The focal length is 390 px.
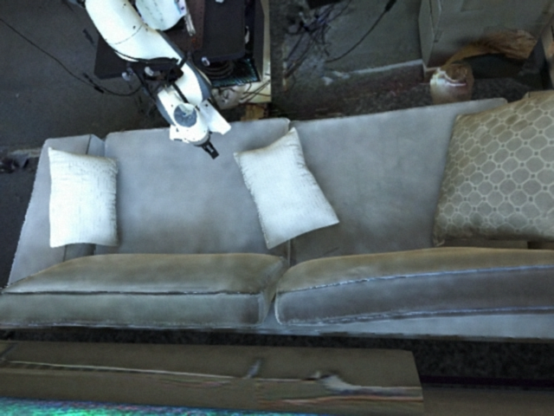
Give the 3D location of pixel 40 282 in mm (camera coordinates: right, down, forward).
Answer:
(-766, 242, 1267)

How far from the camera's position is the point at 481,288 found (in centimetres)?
93.2

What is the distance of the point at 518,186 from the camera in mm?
1149

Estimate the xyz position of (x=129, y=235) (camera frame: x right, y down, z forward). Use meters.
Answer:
(-0.636, 0.118, 1.689)

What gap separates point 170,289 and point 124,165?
33.56 inches

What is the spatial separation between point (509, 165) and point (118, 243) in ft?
4.909

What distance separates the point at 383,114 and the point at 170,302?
1.096 meters

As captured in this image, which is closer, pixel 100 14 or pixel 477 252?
pixel 100 14

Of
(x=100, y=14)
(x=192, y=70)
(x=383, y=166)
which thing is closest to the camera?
(x=100, y=14)

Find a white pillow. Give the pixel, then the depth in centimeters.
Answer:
(77,177), 155.0 centimeters

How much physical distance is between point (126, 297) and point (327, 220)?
0.729 metres

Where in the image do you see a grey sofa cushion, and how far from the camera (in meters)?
(473, 294), 0.932 meters

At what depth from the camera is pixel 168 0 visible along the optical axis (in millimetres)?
1412

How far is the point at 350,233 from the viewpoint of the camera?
1.517 m

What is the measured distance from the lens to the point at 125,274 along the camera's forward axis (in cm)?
124.5

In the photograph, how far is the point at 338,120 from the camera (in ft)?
5.331

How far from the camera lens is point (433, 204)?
1468mm

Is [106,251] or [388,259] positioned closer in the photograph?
[388,259]

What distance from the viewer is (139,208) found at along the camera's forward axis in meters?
1.694
